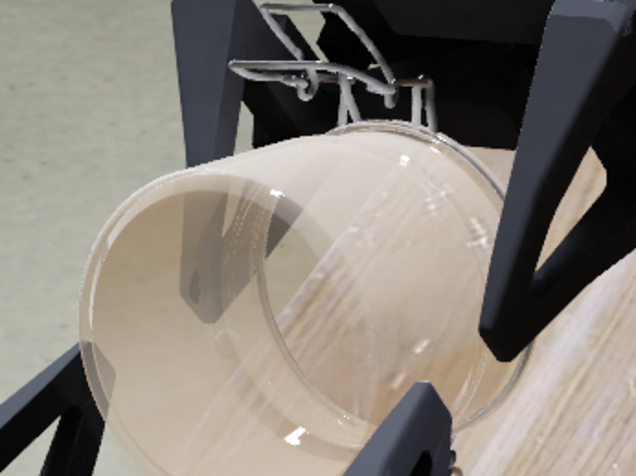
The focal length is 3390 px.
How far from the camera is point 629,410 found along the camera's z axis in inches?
51.31

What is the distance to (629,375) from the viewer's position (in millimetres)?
1321

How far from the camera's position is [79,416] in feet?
2.56

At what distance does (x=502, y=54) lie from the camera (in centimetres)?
83.7

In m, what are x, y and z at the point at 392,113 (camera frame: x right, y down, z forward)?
(0.019, -0.031, 0.851)

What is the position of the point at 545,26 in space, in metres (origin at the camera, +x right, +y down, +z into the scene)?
(0.053, -0.049, 0.787)

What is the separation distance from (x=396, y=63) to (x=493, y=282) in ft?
0.34

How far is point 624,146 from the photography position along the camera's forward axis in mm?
790

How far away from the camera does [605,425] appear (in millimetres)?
1296

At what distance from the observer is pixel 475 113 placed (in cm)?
83.5

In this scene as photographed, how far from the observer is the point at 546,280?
2.558 ft

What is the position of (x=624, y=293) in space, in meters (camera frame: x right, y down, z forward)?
(0.123, 0.022, 1.367)

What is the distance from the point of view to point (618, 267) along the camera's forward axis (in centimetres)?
138.2
